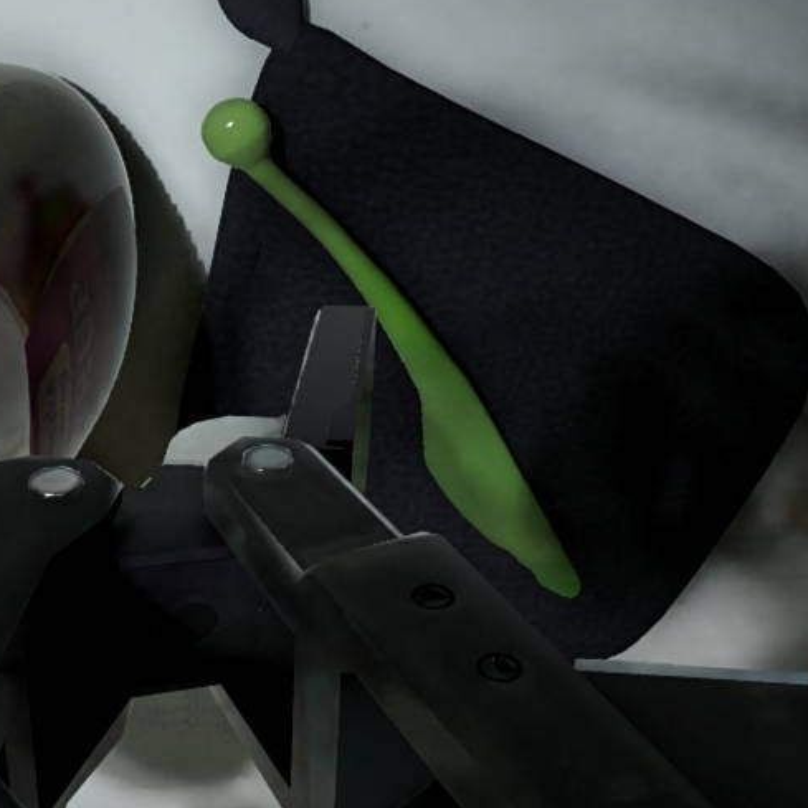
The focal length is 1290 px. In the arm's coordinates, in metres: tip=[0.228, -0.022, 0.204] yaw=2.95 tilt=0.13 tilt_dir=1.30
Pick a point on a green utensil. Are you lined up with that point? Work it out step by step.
Green utensil: pixel (494, 484)
Where the gripper would land: (577, 29)
Offset right in the image ≈ -0.009 m
Offset up in the image ≈ -0.113 m
Image right, in the arm's axes = (cos(yaw), sin(yaw)) = (cos(2.95), sin(2.95)) = (-0.982, 0.190)
Image up, in the arm's axes = (-sin(yaw), cos(yaw)) = (-0.190, -0.982)
Move = offset right * image right + offset up * image up = -0.009 * (-0.982, 0.190) + (-0.113) * (-0.190, -0.982) = (0.030, 0.109) m
New position = tip + move = (0.228, -0.022) + (0.030, 0.109) = (0.258, 0.087) m
Length of the move = sqrt(0.030^2 + 0.109^2) = 0.113 m
Lined up (within 0.02 m)? 0.113 >= 0.02, so no
